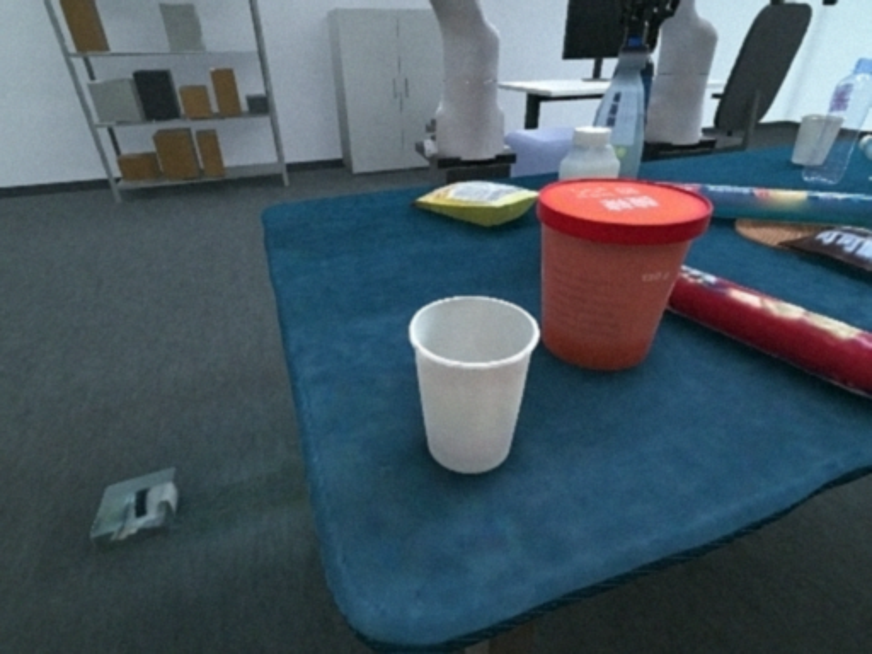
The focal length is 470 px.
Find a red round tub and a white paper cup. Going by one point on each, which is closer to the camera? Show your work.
Red round tub: pixel (590, 322), depth ≈ 34.1 cm
White paper cup: pixel (474, 431), depth ≈ 25.5 cm
Depths: 25.5 < 34.1
Closer to the camera: white paper cup
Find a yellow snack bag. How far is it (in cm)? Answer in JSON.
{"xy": [482, 205], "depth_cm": 61.2}
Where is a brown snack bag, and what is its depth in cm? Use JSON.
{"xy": [857, 244], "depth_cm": 50.3}
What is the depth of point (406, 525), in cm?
24.7
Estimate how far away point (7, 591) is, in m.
0.99
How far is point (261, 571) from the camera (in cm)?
101.8
